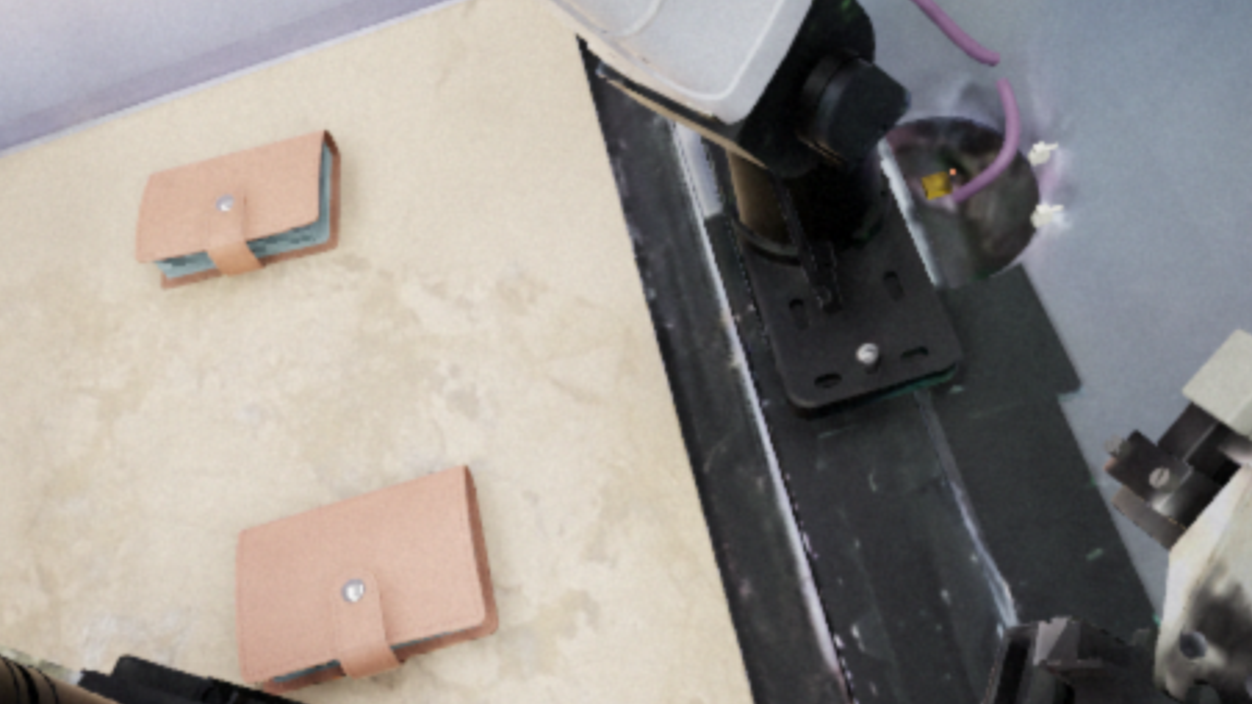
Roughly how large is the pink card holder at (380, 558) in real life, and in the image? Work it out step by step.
Physical span: about 11.1 cm
Opposite edges: (235, 624), (486, 548)
Span in pixels = sqrt((486 - 235)^2 + (624 - 548)^2) = 262 px
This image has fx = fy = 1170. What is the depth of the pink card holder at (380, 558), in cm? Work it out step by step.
Depth = focal length * physical span / span in pixels = 1170 * 11.1 / 262 = 49.6 cm
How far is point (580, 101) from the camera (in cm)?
63.1
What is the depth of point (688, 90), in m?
0.37
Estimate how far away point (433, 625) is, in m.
0.48
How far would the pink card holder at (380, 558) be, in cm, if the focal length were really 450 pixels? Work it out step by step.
Depth = focal length * physical span / span in pixels = 450 * 11.1 / 262 = 19.1 cm
